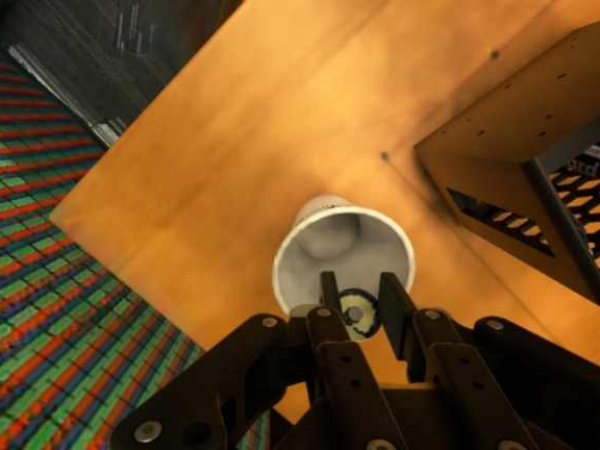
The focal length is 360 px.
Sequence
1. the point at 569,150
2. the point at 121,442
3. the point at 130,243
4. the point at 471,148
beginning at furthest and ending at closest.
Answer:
the point at 130,243
the point at 471,148
the point at 569,150
the point at 121,442

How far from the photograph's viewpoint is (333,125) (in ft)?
0.86

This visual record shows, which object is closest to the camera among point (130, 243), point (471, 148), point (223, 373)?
point (223, 373)

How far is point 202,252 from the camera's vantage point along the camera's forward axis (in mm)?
285

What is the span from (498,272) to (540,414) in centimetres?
21.3

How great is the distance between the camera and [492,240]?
0.24 meters

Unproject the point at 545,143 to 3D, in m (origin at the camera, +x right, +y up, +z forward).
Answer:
(0.096, 0.032, 0.139)

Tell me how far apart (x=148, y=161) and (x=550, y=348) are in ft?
0.85

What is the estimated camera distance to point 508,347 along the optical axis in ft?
0.35

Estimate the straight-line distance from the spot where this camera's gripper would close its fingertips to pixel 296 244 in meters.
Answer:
0.11

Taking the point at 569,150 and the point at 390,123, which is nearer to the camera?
the point at 569,150

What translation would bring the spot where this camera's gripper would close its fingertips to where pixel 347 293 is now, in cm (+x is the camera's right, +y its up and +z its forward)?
(-0.3, -0.2, 0.4)

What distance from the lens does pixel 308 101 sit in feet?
0.84

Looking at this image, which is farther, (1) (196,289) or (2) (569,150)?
(1) (196,289)

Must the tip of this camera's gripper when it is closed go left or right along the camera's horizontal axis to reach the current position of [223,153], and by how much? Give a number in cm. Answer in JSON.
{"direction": "left", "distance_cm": 8.3}

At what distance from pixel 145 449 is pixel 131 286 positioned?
24.5cm

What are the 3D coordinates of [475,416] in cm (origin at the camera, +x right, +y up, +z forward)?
(3.7, -4.0, 7.5)

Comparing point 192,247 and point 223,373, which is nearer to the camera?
point 223,373

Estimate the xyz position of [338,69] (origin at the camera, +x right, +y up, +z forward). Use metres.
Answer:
(0.026, 0.109, 0.251)

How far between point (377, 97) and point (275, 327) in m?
0.20

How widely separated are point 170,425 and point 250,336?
35mm

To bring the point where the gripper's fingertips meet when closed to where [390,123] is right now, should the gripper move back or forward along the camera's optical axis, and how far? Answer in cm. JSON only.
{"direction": "forward", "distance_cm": 9.3}

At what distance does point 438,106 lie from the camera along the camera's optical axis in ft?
0.85

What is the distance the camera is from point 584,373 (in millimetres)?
94

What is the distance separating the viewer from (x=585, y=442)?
0.10 meters

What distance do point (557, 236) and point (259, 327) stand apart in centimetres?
12.9

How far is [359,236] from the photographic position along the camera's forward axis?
275 millimetres
